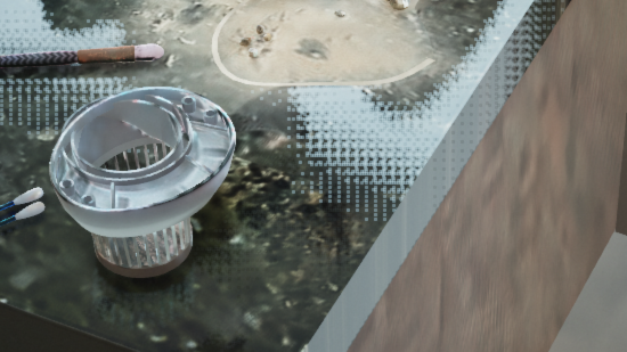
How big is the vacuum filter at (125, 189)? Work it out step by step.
True size ≈ 8.9 cm
Endpoints: (95, 252), (175, 87)
Size in the image = √((175 - 95)² + (252 - 87)²) = 183 px
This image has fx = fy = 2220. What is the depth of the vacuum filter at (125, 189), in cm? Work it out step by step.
Depth = focal length × true size / size in the image = 2220 × 8.9 / 183 = 108.0 cm
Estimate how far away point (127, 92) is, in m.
1.080
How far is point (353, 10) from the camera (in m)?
1.223
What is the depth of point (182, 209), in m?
1.031
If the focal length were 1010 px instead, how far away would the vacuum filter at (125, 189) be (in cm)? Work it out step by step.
Depth = focal length × true size / size in the image = 1010 × 8.9 / 183 = 49.1 cm
